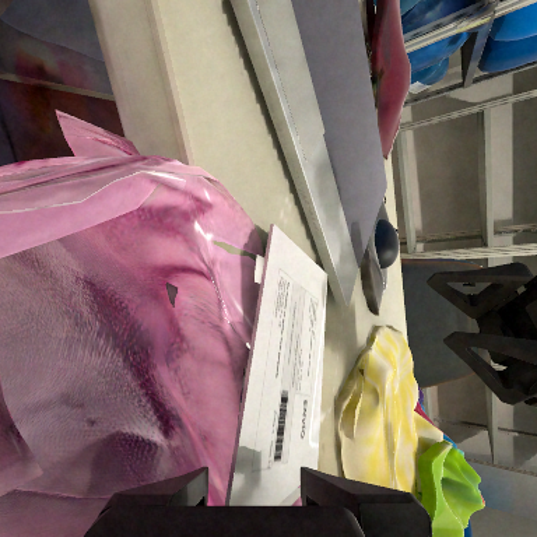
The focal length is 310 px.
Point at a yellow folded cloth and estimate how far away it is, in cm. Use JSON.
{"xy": [379, 382], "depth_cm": 36.7}
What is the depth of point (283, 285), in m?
0.19
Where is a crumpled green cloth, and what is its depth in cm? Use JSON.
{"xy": [450, 471], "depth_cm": 51.7}
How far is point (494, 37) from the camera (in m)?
1.03
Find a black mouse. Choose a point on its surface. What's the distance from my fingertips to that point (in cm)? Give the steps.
Where the fingertips would meet: pixel (254, 480), depth ~ 15.7 cm
Black mouse: pixel (382, 246), depth ~ 46.5 cm
Forward = object depth - fingertip depth = 46.5 - 15.7 = 30.8 cm
Right of the fingertips ~ 20.2 cm
Down from the fingertips ~ -13.8 cm
Distance = sqrt(forward**2 + right**2 + down**2) = sqrt(30.8**2 + 20.2**2 + (-13.8)**2) = 39.3 cm
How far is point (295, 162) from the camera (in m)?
0.21
